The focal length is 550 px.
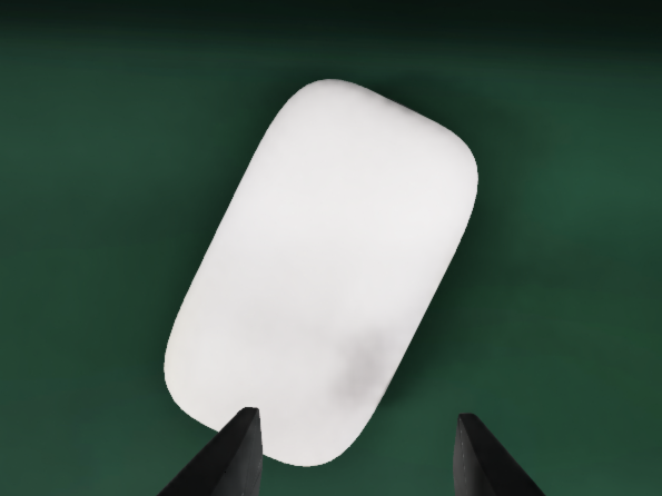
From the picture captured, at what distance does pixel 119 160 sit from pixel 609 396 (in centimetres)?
16.6

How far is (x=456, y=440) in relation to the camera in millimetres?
104

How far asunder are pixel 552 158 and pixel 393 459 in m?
0.104

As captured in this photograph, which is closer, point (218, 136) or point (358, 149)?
point (358, 149)

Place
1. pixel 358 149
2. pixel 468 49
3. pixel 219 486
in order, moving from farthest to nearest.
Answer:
pixel 468 49, pixel 358 149, pixel 219 486

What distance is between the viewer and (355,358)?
0.132 meters

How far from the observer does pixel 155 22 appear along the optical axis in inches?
6.62

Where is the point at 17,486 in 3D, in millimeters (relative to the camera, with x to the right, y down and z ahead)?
(-98, 74, 182)

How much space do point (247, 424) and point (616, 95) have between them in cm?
14.1

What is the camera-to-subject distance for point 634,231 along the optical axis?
163mm

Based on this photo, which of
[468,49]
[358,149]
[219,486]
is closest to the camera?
[219,486]

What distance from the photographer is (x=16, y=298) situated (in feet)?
0.582

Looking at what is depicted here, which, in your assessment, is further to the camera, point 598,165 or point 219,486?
point 598,165

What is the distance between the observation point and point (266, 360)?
0.132 metres

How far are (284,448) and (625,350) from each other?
10.7cm

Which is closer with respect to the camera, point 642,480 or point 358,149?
point 358,149

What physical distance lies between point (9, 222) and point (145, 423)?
7.5 centimetres

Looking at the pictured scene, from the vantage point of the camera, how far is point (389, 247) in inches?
5.06

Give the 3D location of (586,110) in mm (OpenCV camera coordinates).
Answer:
(77, -41, 162)

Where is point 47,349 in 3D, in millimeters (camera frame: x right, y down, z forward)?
(-88, 31, 178)

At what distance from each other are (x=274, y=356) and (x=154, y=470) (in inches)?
3.02

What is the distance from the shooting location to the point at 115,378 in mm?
177

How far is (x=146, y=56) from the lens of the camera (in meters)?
0.169
